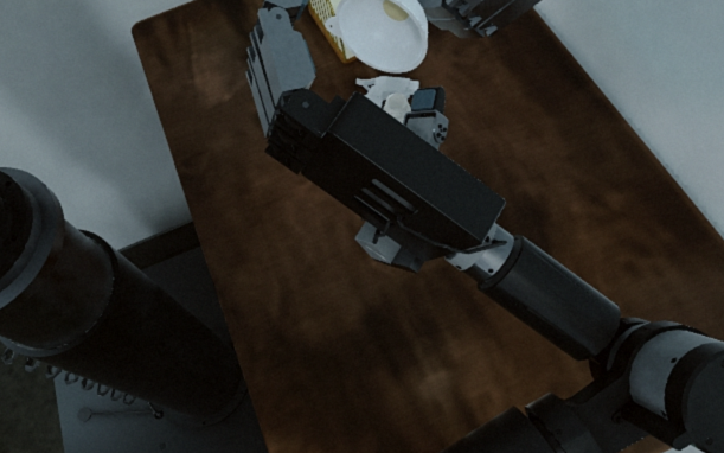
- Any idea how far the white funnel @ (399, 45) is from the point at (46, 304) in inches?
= 16.7
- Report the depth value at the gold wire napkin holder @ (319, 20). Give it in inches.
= 36.4
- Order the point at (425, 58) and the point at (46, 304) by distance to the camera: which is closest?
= point at (46, 304)
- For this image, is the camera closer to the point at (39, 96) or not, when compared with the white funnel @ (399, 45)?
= No.
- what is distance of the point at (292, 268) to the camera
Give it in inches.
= 29.8
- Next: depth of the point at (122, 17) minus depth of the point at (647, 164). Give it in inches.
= 8.3
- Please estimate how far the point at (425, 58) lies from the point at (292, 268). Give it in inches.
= 15.5
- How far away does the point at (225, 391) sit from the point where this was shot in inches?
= 41.6
